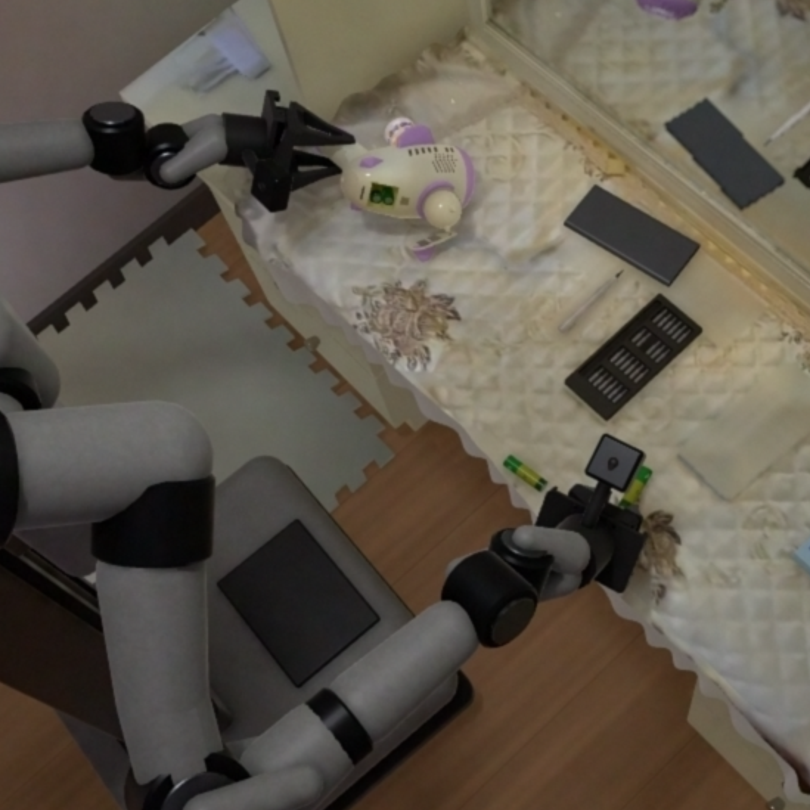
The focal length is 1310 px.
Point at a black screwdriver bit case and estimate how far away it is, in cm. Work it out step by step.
Position in the image: (601, 407)
Endpoints: (584, 402), (681, 311)
Span in the image = sqrt((681 - 584)^2 + (402 - 311)^2) = 133 px
Actual span ≈ 14.8 cm
Depth = focal length * actual span / span in the image = 1310 * 14.8 / 133 = 145.8 cm
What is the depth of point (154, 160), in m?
1.393
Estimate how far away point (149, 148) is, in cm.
139.5
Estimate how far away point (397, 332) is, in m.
1.452
